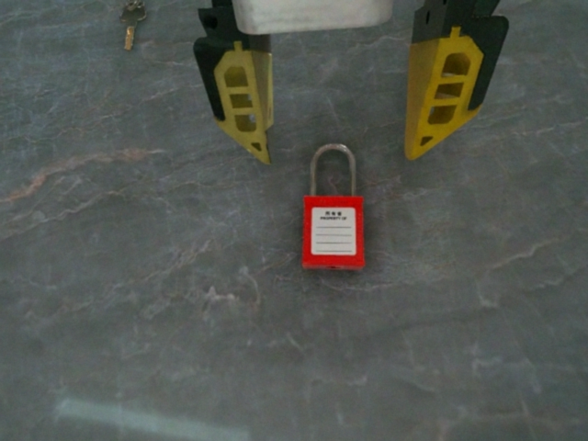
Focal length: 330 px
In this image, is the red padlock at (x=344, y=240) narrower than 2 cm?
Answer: nope
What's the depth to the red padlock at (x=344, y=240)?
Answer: 20 cm
